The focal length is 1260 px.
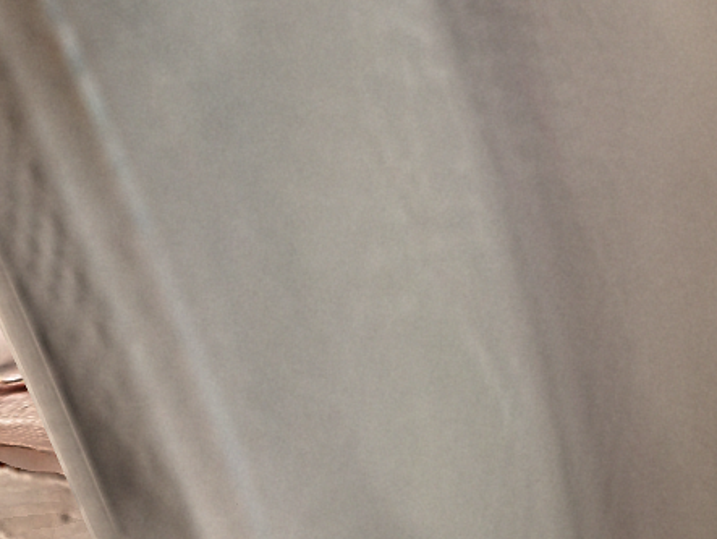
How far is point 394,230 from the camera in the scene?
66 mm

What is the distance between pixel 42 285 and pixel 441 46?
0.105ft

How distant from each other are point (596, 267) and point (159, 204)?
0.04m

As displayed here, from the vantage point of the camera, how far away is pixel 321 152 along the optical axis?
0.06 m

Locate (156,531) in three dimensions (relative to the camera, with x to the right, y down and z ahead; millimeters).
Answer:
(-9, 12, 56)

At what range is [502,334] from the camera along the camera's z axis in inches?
2.97

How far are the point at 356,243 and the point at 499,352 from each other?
16 mm

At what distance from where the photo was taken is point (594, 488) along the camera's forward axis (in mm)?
84

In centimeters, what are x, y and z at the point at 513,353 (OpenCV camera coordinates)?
(0.9, 0.5, 7.6)

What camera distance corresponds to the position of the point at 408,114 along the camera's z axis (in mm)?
71

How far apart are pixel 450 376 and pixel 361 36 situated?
0.063 feet

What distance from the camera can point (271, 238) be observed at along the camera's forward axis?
5.7 cm

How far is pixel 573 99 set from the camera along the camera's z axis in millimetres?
91

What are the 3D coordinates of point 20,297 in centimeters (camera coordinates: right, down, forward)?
(-1.5, 0.1, 5.6)

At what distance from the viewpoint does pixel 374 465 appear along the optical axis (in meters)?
0.06

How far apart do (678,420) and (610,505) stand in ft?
0.05

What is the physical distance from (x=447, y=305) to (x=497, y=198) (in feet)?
0.04

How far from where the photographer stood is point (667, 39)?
4.30 inches
